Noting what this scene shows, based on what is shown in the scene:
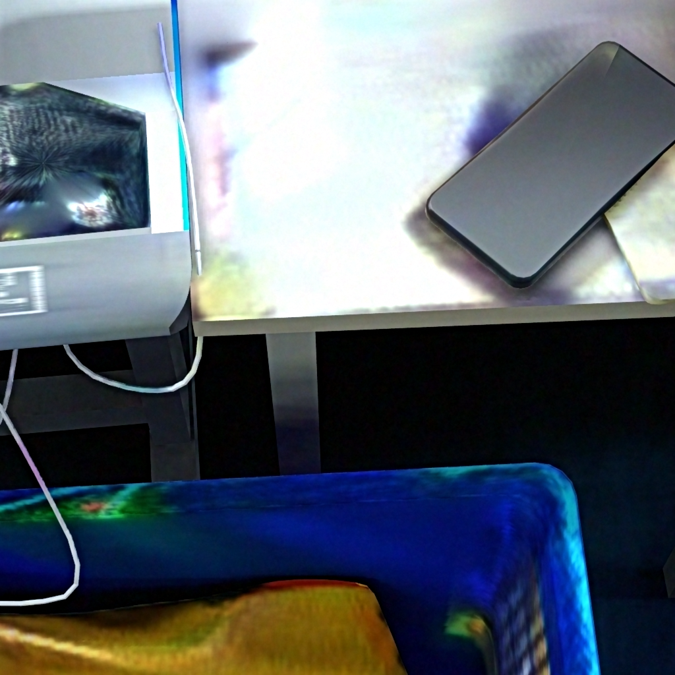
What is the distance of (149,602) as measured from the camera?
39.67 inches

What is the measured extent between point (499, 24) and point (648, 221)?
155 millimetres

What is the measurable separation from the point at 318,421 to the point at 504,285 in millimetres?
280

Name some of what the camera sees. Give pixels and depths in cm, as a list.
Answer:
- black phone (530, 187): 82.4 cm
- white cable (58, 514): 88.8 cm
- white cord (180, 118): 84.6 cm

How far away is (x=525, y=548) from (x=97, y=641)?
266 mm

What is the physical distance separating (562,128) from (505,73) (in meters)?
0.054

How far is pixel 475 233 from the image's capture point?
2.661 feet

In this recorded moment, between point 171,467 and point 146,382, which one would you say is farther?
point 171,467

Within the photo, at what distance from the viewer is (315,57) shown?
0.879 meters

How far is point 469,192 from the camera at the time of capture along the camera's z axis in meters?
0.823

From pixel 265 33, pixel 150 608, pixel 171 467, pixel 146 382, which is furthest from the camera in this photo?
pixel 171 467

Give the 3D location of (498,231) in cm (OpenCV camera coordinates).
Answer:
(8.4, -5.5, 81.2)

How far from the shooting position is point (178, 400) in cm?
143.7

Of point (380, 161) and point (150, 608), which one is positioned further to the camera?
point (150, 608)

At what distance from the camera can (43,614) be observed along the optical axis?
0.942 meters

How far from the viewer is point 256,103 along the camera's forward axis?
2.838 ft

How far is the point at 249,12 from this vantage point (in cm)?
89.4

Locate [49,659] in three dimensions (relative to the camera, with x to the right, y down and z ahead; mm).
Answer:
(-174, 194, 939)
